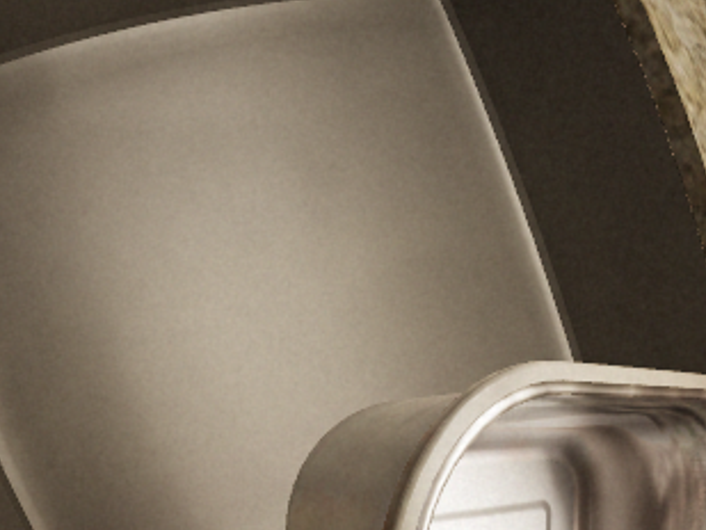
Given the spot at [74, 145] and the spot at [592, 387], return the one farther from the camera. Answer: The spot at [74, 145]
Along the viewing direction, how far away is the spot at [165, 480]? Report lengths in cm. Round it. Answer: Around 34 cm
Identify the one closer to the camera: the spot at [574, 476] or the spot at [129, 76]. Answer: The spot at [574, 476]
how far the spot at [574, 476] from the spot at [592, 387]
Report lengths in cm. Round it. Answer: Around 9 cm
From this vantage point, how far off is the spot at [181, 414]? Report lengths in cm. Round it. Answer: Around 35 cm
